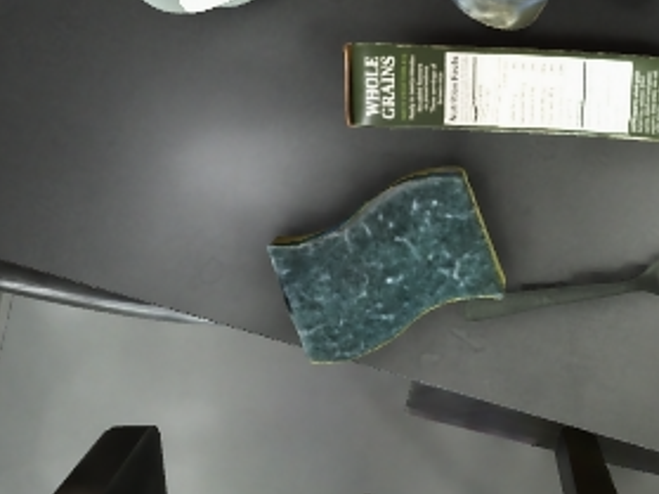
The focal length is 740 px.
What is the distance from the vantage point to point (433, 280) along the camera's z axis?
1.248 ft

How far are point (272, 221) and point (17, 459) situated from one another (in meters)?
1.259

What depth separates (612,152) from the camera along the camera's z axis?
0.375 metres

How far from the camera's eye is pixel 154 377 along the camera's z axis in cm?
142.2

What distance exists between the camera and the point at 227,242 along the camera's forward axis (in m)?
0.425

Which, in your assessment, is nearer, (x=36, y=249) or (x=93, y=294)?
(x=36, y=249)

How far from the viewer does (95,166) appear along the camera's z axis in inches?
16.95

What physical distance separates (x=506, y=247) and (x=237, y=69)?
0.566 feet

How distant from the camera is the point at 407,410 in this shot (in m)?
1.298

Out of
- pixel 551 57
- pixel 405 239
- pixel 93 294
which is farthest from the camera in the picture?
pixel 93 294

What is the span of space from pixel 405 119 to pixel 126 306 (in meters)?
0.296

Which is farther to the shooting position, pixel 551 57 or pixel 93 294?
pixel 93 294

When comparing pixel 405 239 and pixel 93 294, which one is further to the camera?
pixel 93 294

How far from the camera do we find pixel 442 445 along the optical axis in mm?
1349

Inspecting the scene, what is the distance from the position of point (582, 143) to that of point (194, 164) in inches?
8.23

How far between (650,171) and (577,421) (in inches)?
5.75

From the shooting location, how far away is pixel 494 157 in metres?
0.388

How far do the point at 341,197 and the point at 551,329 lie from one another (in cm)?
13.6

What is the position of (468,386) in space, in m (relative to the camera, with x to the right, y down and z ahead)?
(0.079, 0.078, 0.417)

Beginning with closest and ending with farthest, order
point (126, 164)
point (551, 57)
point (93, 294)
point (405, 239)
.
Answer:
point (551, 57), point (405, 239), point (126, 164), point (93, 294)

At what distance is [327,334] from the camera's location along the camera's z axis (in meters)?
0.397

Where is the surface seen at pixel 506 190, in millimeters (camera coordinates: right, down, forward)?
(95, -30, 390)

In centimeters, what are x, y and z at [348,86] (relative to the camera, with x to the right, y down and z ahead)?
(0.8, -6.5, 30.1)
